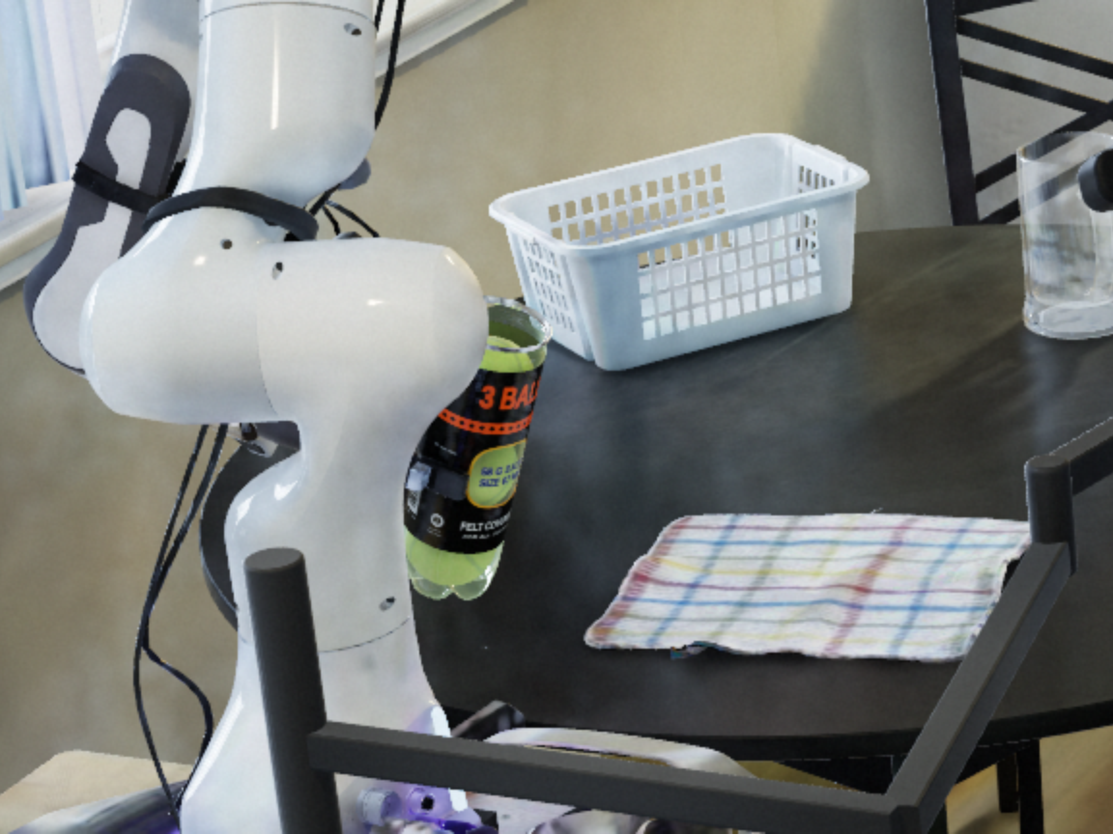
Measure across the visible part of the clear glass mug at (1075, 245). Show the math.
Real span: about 17.3 cm
Edges: (1064, 133), (1085, 337)
Span in pixels = sqrt((1085 - 1064)^2 + (337 - 133)^2) = 205 px
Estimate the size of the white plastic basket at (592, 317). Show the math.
Real span: about 28.8 cm
Edges: (524, 292), (855, 209)
Span in pixels = sqrt((855 - 524)^2 + (292 - 209)^2) = 341 px
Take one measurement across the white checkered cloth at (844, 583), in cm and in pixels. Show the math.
Real span: about 27.7 cm
Edges: (622, 579), (1000, 587)
Span in pixels = sqrt((1000 - 622)^2 + (587 - 579)^2) = 378 px
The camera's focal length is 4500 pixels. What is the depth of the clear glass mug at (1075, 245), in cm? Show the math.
Depth = focal length * real span / span in pixels = 4500 * 17.3 / 205 = 379.8 cm
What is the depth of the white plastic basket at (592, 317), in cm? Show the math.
Depth = focal length * real span / span in pixels = 4500 * 28.8 / 341 = 380.1 cm
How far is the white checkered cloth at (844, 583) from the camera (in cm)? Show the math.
Depth = focal length * real span / span in pixels = 4500 * 27.7 / 378 = 329.8 cm
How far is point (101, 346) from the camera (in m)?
2.749
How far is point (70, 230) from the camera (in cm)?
309.5
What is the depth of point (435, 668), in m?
3.172
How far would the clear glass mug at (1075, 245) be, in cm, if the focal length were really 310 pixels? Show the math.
Depth = focal length * real span / span in pixels = 310 * 17.3 / 205 = 26.2 cm
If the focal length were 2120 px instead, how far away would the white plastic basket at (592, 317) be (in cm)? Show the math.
Depth = focal length * real span / span in pixels = 2120 * 28.8 / 341 = 179.0 cm
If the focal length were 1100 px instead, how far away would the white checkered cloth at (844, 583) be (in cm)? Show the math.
Depth = focal length * real span / span in pixels = 1100 * 27.7 / 378 = 80.6 cm
